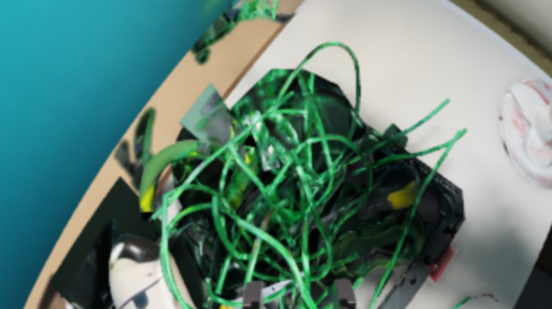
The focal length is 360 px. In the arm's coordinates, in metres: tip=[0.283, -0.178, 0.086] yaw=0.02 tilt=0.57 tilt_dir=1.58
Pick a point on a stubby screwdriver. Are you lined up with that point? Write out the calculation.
Stubby screwdriver: at (380, 199)
Where the gripper would land: (294, 277)
Offset right in the picture ≈ 0.070 m
Offset up in the picture ≈ 0.057 m
Picture right, in the arm's axes = (cos(yaw), sin(yaw)) = (cos(0.02), sin(0.02)) = (1.000, 0.020)
Picture up, in the arm's axes = (-sin(yaw), cos(yaw)) = (-0.020, 1.000)
Move = offset right * picture right + offset up * picture up = 0.070 * (1.000, 0.020) + 0.057 * (-0.020, 1.000) = (0.069, 0.058) m
Target = tip + move = (0.283, -0.178) + (0.069, 0.058) = (0.352, -0.120) m
Length of the move = sqrt(0.069^2 + 0.058^2) = 0.090 m
Lined up (within 0.02 m)? 0.090 >= 0.02, so no
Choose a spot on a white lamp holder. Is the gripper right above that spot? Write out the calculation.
White lamp holder: at (546, 116)
Where the gripper would land: (294, 277)
Offset right in the picture ≈ 0.278 m
Offset up in the picture ≈ 0.140 m
Picture right, in the arm's axes = (cos(yaw), sin(yaw)) = (cos(0.02), sin(0.02)) = (1.000, 0.020)
Picture up, in the arm's axes = (-sin(yaw), cos(yaw)) = (-0.020, 1.000)
Move = offset right * picture right + offset up * picture up = 0.278 * (1.000, 0.020) + 0.140 * (-0.020, 1.000) = (0.275, 0.146) m
Target = tip + move = (0.283, -0.178) + (0.275, 0.146) = (0.558, -0.032) m
Length of the move = sqrt(0.275^2 + 0.146^2) = 0.311 m
Lined up (within 0.02 m)? 0.311 >= 0.02, so no
